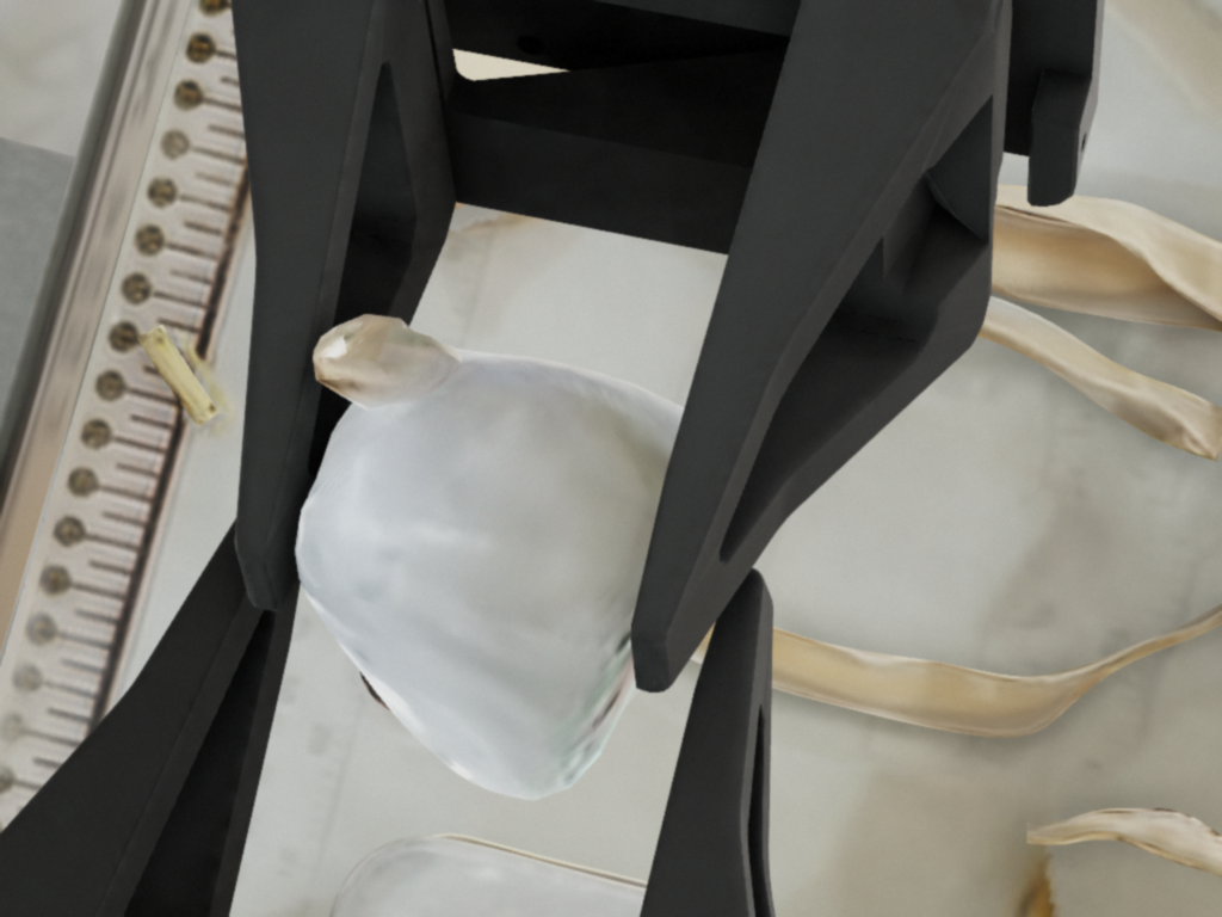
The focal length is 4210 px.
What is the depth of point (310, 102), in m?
0.461
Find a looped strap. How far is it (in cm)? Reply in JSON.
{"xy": [850, 676], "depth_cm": 80.9}
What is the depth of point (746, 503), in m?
0.468
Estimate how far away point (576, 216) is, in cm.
52.0
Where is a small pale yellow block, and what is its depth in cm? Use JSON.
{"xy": [176, 371], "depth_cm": 81.7}
